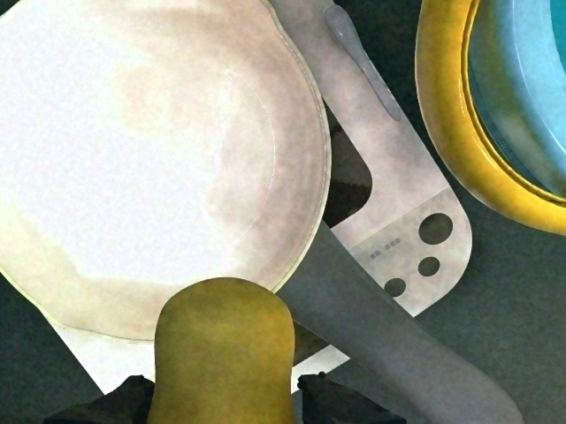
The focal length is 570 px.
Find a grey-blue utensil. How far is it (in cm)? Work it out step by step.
Position in the image: (347, 40)
Endpoints: (328, 6), (397, 120)
Size in the image = √((397 − 328)² + (120 − 6)²) = 133 px
Physical size ≈ 4.5 cm
Distance = focal length × physical size ÷ size in the image = 570 × 4.5 ÷ 133 = 19.3 cm
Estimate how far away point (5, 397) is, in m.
0.267
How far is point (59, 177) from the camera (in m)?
0.208
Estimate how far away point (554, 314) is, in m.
0.250
